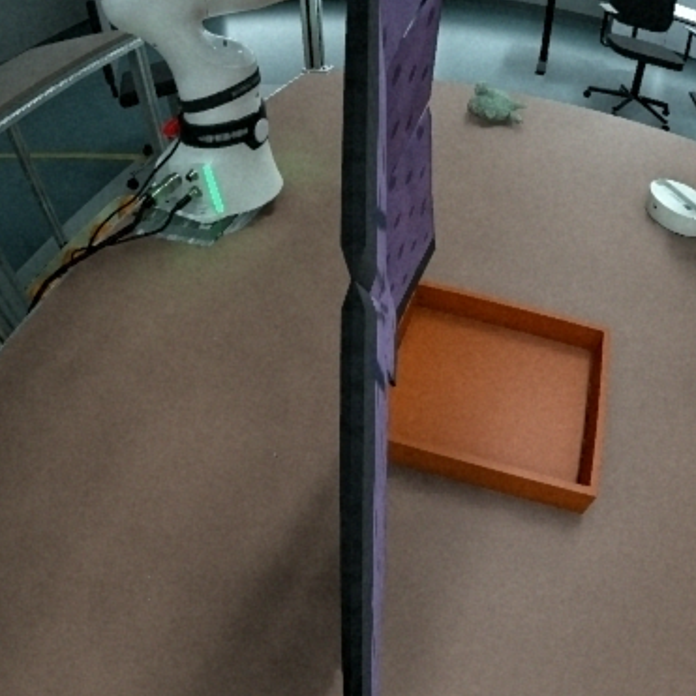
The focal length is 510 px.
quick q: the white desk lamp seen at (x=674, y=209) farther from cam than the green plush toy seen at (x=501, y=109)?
no
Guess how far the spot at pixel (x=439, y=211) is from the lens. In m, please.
It's about 0.742 meters away.
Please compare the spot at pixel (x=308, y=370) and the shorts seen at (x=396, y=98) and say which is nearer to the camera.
The shorts seen at (x=396, y=98).
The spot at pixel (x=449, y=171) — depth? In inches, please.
Its depth is about 32.3 inches.
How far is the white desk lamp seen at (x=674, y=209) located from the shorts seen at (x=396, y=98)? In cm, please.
It's about 72.1 centimeters.
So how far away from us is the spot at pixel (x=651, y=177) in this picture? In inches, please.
Estimated at 32.5 inches.
